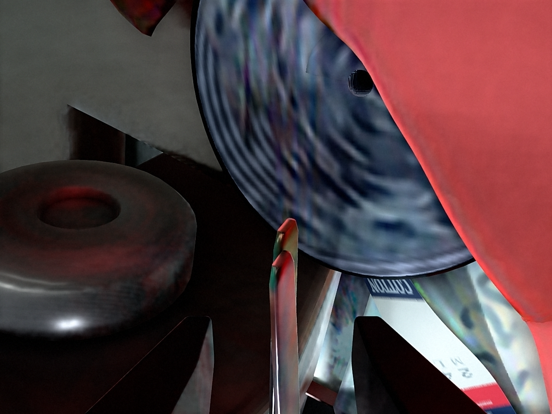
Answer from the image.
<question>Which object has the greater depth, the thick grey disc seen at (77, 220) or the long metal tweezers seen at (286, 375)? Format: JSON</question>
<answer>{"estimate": "thick grey disc"}</answer>
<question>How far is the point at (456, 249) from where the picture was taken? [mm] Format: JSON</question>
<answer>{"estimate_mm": 114}</answer>
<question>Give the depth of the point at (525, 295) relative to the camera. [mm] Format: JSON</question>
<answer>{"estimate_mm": 106}</answer>
